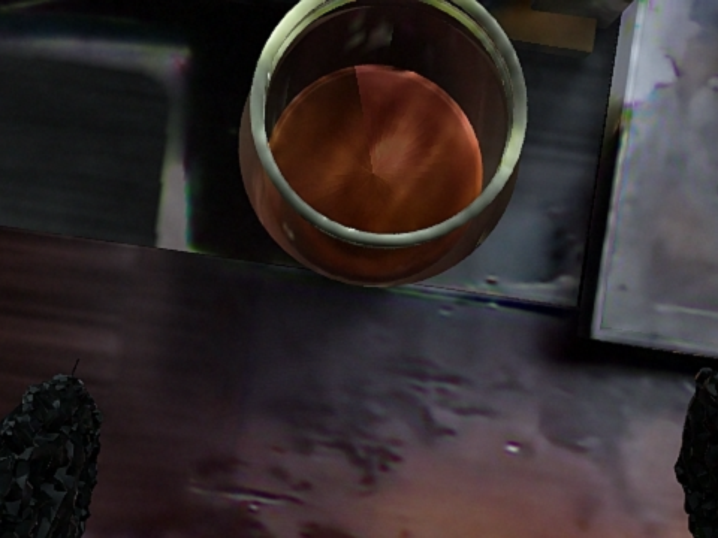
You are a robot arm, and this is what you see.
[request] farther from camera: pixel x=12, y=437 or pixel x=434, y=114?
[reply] pixel x=434, y=114
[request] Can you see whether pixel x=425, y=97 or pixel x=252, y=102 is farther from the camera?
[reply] pixel x=425, y=97
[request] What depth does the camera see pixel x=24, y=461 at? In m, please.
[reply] 0.091 m
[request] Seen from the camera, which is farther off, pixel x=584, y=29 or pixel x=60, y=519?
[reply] pixel x=584, y=29
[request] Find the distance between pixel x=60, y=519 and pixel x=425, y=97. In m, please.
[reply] 0.180 m
